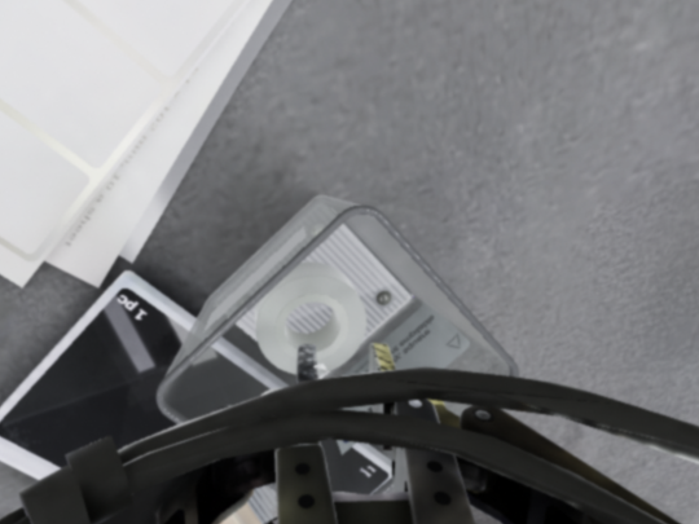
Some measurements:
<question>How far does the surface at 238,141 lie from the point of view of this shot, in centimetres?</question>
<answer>18.9 cm.</answer>
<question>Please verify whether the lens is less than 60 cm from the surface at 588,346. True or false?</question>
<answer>True.</answer>
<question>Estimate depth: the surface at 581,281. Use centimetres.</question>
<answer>26.4 cm.</answer>
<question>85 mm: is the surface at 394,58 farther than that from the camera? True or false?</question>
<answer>True.</answer>
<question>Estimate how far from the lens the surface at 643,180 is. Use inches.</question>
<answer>9.9 in.</answer>
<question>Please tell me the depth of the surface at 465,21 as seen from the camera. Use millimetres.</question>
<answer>196 mm.</answer>
